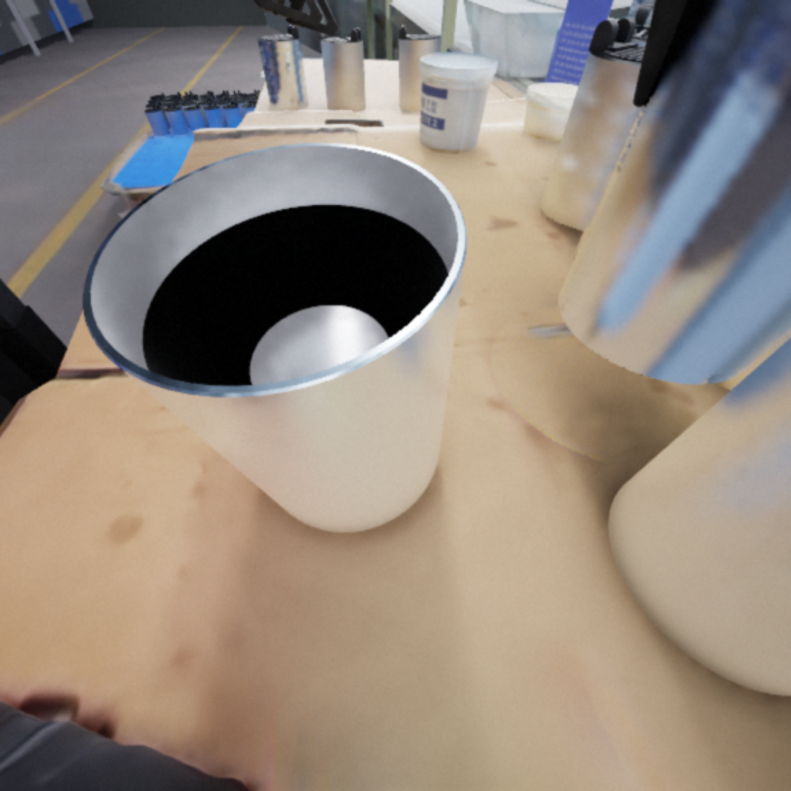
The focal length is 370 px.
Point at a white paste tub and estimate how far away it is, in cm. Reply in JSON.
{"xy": [445, 106], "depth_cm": 40.7}
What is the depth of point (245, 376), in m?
0.15
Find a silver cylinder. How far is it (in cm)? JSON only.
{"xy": [348, 57], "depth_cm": 71.9}
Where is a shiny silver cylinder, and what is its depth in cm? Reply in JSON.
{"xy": [277, 65], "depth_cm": 74.1}
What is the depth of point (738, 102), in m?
0.09
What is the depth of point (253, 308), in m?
0.14
